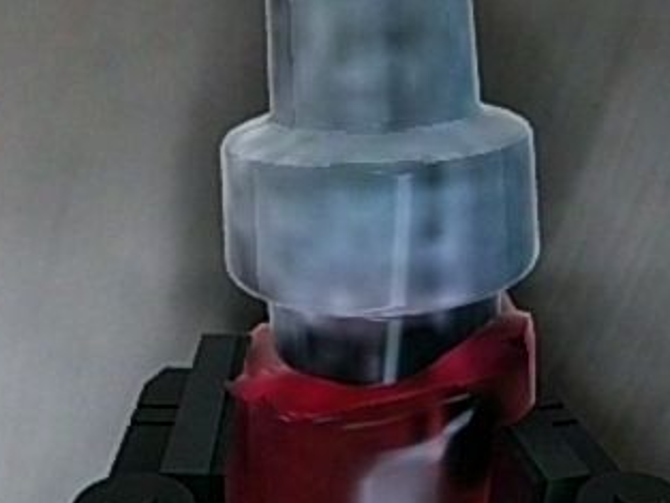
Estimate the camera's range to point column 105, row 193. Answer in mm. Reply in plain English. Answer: It's roughly 120 mm from the lens.
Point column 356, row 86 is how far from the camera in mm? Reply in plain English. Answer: About 83 mm.
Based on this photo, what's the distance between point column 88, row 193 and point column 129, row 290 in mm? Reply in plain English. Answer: I'd say 16 mm.
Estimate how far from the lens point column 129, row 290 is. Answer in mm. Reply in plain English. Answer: Estimated at 125 mm.
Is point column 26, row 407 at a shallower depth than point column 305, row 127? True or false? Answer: False.
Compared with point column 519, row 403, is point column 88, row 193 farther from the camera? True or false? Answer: True.
